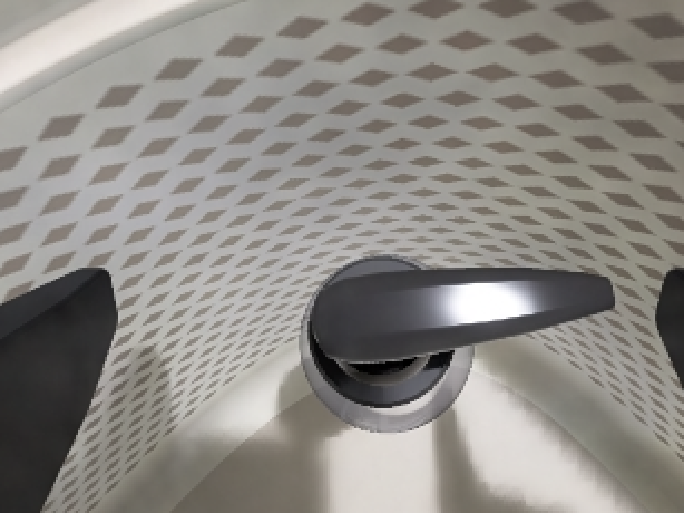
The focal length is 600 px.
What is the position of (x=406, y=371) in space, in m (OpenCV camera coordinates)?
(0.011, 0.018, 0.101)

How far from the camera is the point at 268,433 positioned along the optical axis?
22.5 cm

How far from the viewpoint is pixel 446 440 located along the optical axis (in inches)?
8.62

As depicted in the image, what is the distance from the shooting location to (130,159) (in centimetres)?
9.8

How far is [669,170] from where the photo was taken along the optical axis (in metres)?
0.10

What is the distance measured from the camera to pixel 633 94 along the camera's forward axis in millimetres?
86

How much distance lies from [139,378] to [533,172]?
0.382 ft

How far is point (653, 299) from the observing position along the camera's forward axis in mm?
133

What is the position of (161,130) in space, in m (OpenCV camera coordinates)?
(-0.029, -0.021, 0.095)

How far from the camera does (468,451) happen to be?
21.8 centimetres

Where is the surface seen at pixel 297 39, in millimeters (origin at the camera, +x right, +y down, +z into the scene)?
(-6, -32, 85)

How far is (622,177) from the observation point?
10.4cm

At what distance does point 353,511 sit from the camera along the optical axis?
0.714ft
